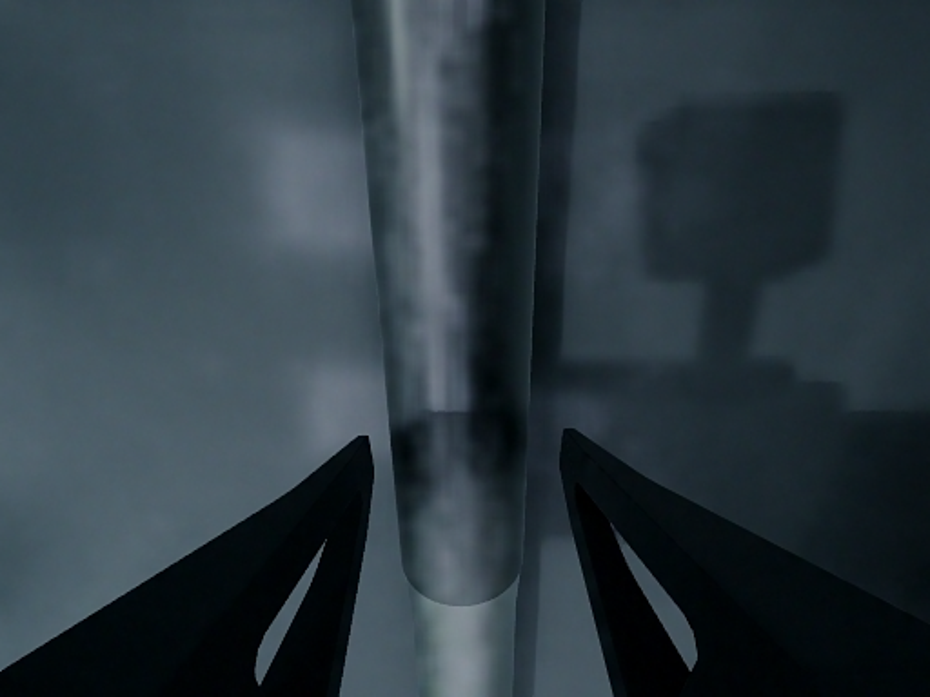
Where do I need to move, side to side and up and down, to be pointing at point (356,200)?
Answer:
Left: 3.1cm and up: 6.2cm
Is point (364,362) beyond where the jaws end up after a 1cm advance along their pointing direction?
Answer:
Yes
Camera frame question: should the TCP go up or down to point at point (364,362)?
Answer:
Up
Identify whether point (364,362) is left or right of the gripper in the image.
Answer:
Left
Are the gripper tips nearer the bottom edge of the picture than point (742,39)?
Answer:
Yes
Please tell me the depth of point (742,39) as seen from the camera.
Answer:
9.7cm
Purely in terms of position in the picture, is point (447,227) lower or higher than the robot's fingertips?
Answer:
Higher
